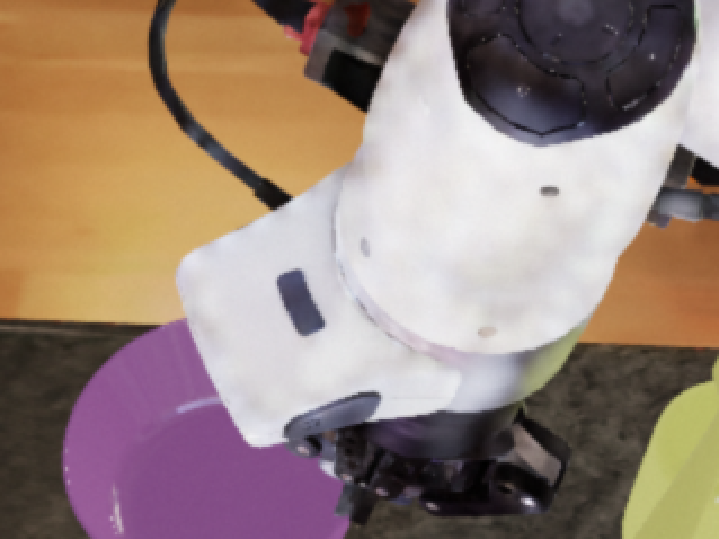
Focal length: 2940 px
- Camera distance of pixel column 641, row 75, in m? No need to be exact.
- 0.79 metres
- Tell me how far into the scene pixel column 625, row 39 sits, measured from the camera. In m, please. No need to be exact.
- 0.80 metres
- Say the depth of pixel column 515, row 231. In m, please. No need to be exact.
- 0.82 metres
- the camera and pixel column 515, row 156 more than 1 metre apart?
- no
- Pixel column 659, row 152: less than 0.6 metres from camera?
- no
